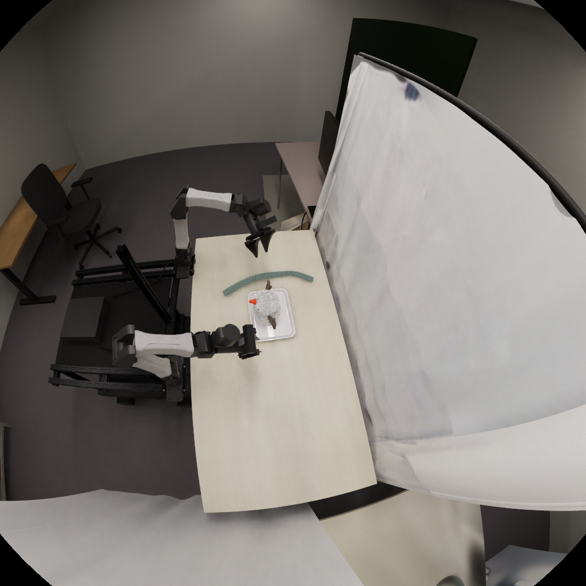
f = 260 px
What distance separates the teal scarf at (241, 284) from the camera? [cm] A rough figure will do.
128 centimeters
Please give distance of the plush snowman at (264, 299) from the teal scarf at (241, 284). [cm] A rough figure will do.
27 centimeters
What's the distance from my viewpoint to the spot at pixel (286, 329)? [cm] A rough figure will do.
118 centimeters
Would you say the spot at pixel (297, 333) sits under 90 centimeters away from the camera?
no
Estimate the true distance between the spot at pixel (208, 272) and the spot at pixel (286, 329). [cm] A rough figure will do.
51 centimeters
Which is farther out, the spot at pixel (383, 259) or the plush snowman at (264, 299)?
the plush snowman at (264, 299)
